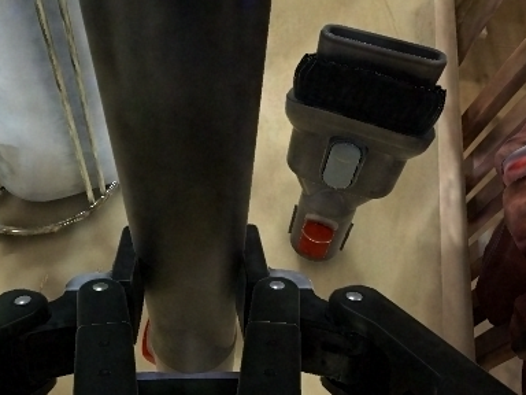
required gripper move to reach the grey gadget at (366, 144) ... right: 8.5 centimeters / up: 1.0 centimeters / forward: 9.4 centimeters
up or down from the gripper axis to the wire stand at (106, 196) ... down
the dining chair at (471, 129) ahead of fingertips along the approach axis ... 35.3 centimeters
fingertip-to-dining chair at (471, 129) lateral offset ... right: 26.4 centimeters
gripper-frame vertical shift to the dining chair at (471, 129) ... down: 5.1 centimeters
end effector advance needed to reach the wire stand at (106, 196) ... 19.3 centimeters
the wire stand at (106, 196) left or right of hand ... left
